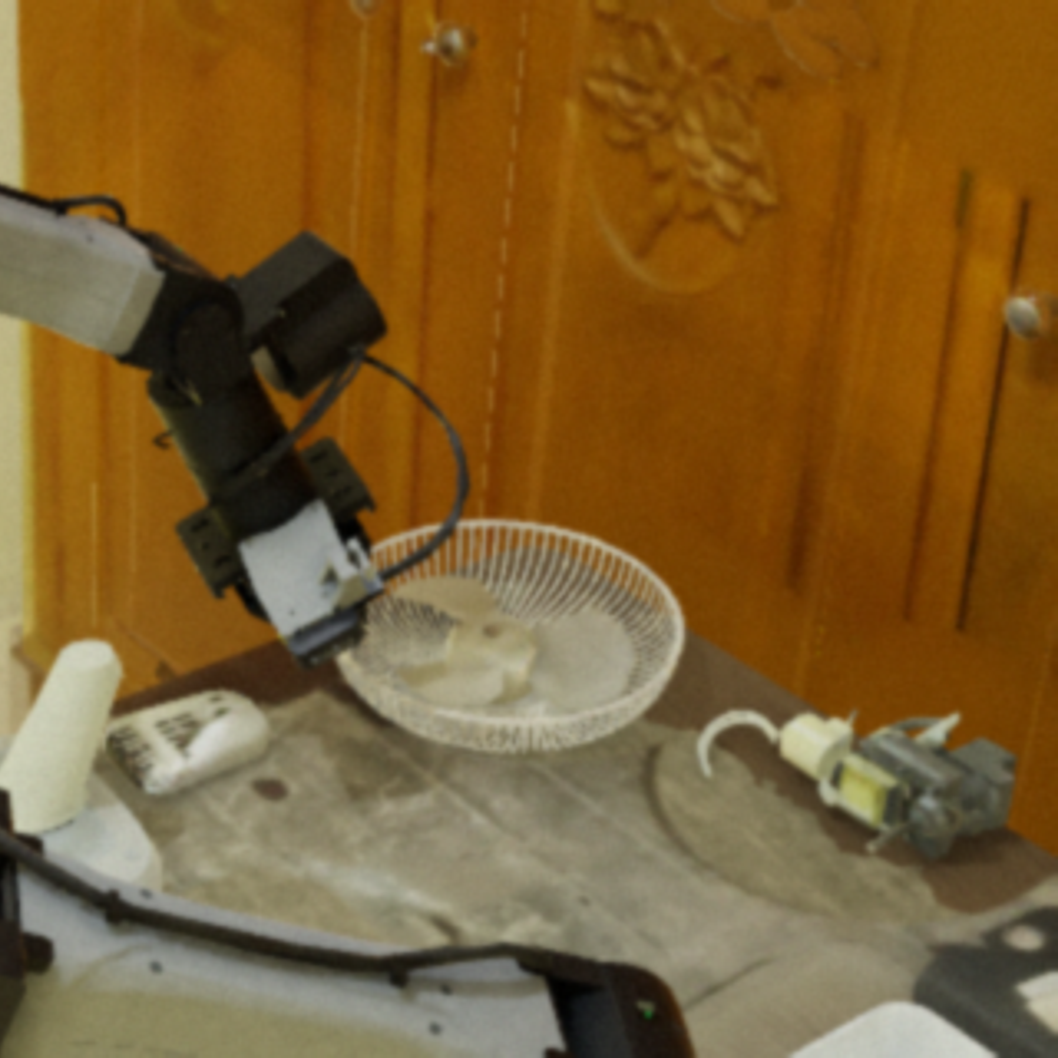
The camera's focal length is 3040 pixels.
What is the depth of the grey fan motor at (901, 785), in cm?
163.1
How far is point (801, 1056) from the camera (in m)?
1.46
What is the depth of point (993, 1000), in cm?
154.3
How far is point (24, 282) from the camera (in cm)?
148.2
